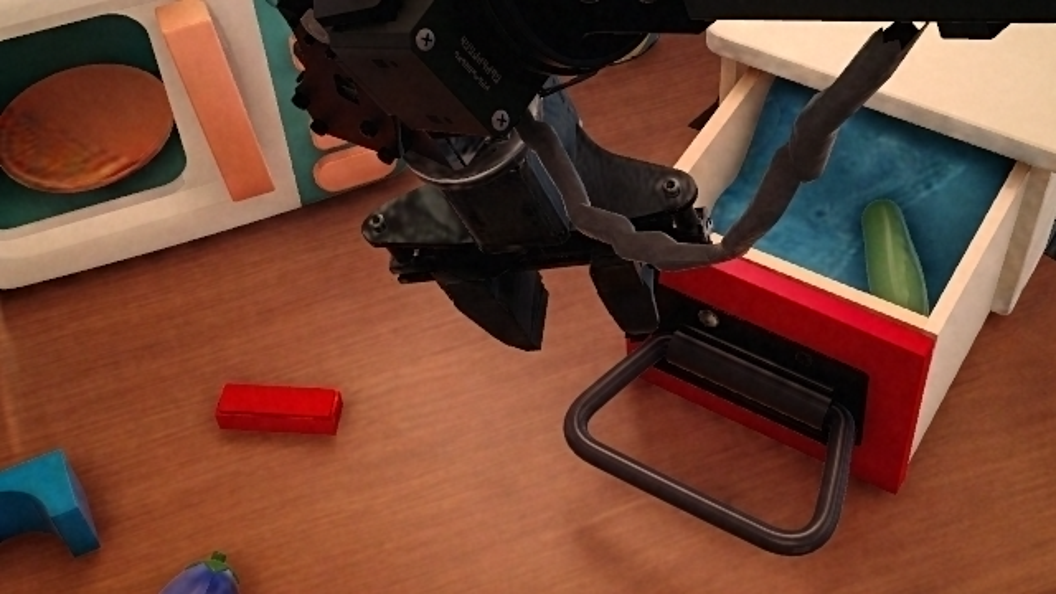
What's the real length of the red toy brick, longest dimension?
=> 4.9 cm
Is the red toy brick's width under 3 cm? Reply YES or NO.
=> YES
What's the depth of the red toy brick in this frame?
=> 55.4 cm
